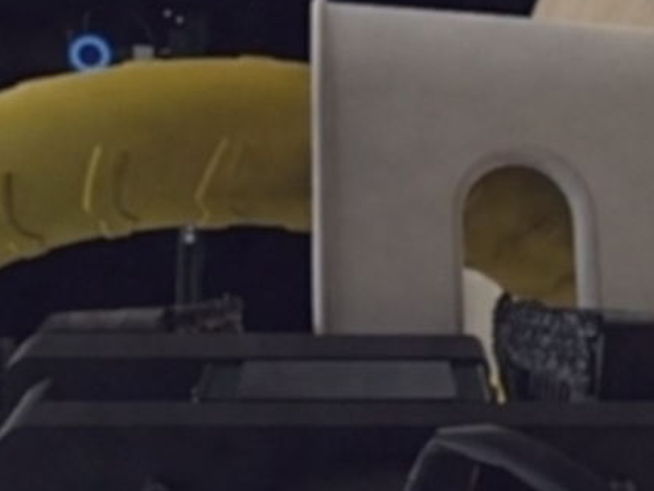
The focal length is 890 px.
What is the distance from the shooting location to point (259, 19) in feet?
6.001

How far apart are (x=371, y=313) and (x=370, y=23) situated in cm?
7.2

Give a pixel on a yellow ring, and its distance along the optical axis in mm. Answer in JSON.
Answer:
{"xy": [153, 162], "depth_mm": 202}

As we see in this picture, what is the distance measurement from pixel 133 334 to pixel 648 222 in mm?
126

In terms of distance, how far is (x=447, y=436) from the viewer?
0.079 m

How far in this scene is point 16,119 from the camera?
0.680 feet

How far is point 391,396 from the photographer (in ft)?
0.387

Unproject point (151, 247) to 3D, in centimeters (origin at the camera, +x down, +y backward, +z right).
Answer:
(0.2, -169.2, -33.0)

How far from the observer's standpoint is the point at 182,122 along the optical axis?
20.1 centimetres

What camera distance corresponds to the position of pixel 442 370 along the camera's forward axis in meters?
0.125

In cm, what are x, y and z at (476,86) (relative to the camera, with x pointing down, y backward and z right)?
(-3.7, -20.7, 3.5)

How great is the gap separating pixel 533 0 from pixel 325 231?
60.20 inches

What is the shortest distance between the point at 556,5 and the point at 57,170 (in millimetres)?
417

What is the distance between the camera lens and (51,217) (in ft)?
0.692

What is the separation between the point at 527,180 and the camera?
0.223m
